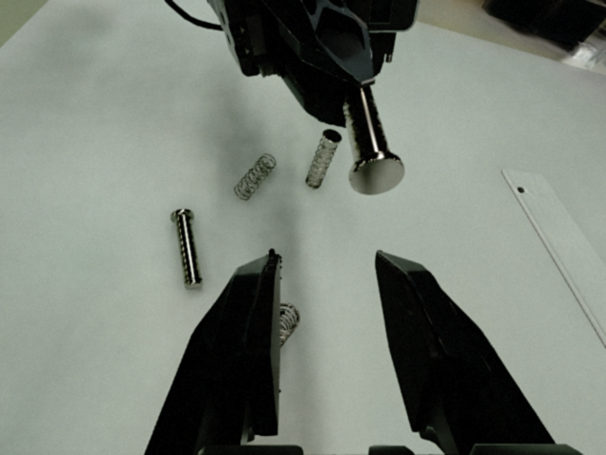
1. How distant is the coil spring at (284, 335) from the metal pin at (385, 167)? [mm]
109
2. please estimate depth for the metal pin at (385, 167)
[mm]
89
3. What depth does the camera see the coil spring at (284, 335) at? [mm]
160
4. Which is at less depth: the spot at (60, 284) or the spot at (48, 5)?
spot at (60, 284)
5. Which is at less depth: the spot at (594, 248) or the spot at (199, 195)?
spot at (199, 195)
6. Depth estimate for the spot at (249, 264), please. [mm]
89
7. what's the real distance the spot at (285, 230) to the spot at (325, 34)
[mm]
157
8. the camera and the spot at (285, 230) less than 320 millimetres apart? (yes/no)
Yes.
